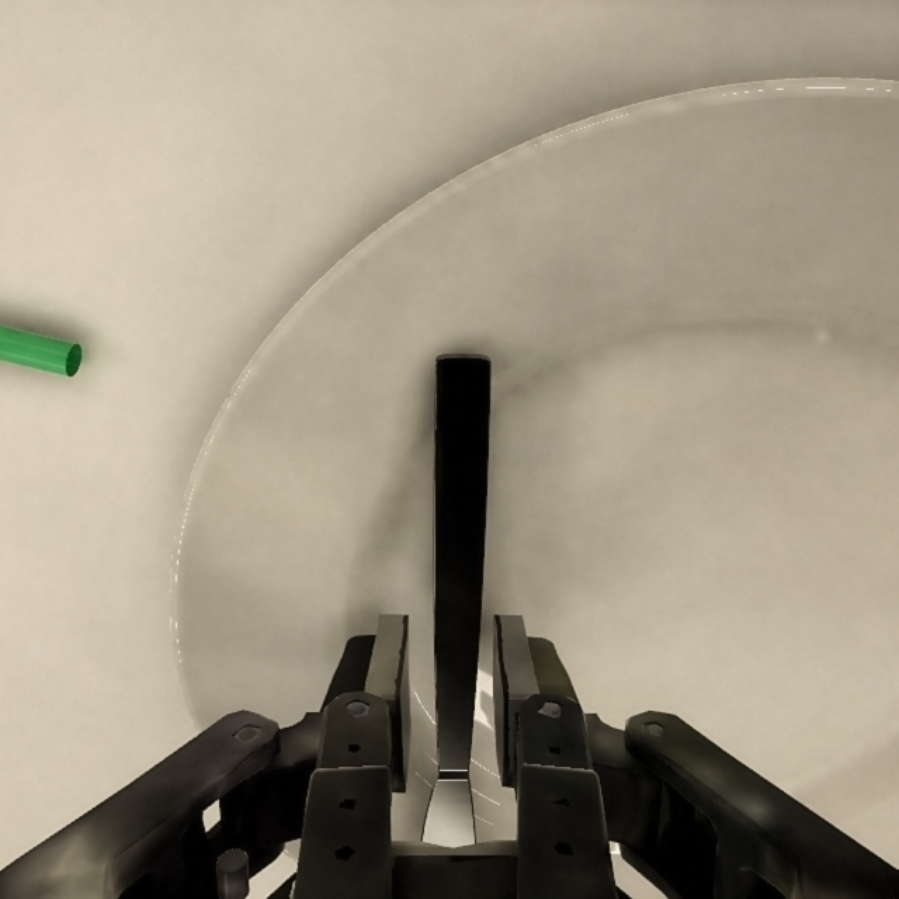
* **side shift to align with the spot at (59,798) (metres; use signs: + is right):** -0.130
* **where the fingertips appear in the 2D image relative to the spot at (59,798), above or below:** above
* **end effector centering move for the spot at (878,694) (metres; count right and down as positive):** (+0.119, +0.024)
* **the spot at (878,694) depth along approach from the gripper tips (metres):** 0.019
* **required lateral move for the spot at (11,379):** left
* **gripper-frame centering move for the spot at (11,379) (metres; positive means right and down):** (-0.106, -0.065)
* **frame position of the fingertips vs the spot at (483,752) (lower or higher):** higher
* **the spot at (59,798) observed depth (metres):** 0.240
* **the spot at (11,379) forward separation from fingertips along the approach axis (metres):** 0.011
